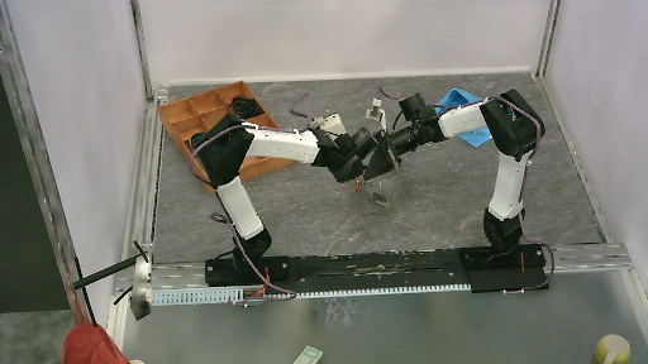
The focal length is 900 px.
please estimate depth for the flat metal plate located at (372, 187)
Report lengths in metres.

about 2.29 metres

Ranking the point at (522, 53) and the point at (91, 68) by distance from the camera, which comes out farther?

the point at (522, 53)

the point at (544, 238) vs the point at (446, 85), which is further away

the point at (446, 85)

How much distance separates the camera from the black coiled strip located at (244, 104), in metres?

about 2.52 metres

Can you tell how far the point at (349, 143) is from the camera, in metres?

about 1.98 metres

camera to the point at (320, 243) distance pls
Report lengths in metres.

about 2.21 metres

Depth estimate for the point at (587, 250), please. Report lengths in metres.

about 2.19 metres

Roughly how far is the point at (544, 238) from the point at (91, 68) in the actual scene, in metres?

about 1.15 metres

